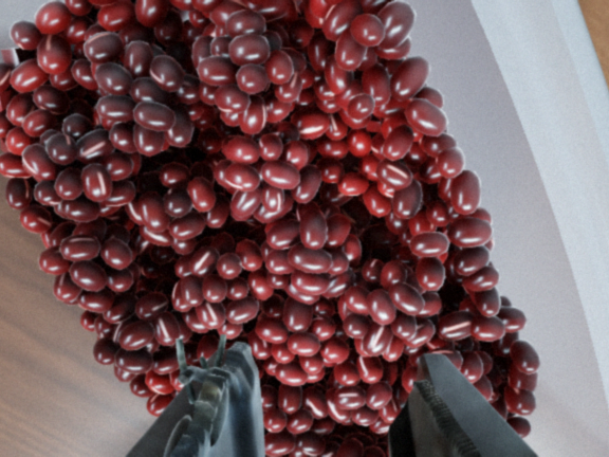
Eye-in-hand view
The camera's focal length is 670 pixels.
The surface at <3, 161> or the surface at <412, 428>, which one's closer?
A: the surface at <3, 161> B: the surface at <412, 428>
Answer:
B: the surface at <412, 428>
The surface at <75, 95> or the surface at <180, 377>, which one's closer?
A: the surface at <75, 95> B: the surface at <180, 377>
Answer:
B: the surface at <180, 377>
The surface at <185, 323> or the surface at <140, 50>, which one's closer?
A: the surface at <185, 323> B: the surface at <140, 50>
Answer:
B: the surface at <140, 50>
